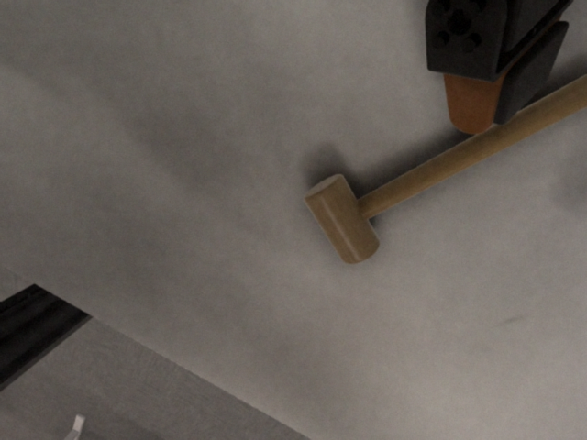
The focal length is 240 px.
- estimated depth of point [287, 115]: 13 cm
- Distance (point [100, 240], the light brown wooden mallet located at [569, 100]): 29 cm
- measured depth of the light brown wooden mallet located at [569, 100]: 10 cm
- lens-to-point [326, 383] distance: 21 cm
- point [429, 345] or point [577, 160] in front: point [577, 160]
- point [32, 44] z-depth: 14 cm
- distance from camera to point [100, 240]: 19 cm
